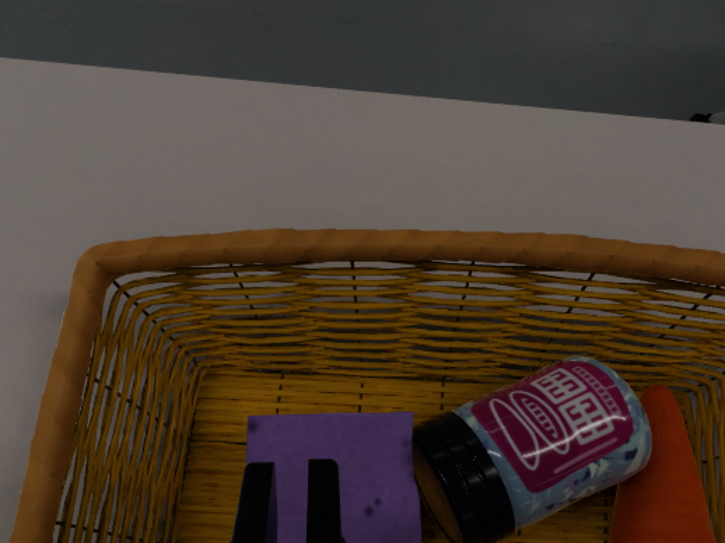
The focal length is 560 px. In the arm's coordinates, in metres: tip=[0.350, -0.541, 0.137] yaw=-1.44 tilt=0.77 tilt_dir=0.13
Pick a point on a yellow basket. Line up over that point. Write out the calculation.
Yellow basket: at (228, 406)
Spot straight below the gripper: (301, 494)
Offset right in the picture ≈ -0.035 m
Offset up in the picture ≈ 0.039 m
Picture right, in the arm's axes = (cos(yaw), sin(yaw)) = (cos(-1.44), sin(-1.44)) = (0.130, -0.991)
Picture up, in the arm's axes = (-sin(yaw), cos(yaw)) = (0.991, 0.130)
Move = offset right × picture right + offset up × picture up = -0.035 × (0.130, -0.991) + 0.039 × (0.991, 0.130) = (0.034, 0.040) m
New position = tip + move = (0.350, -0.541) + (0.034, 0.040) = (0.384, -0.501) m
Distance to move = √(0.034² + 0.040²) = 0.052 m
Lined up before moving (within 0.02 m)? 0.052 ≥ 0.02, so no
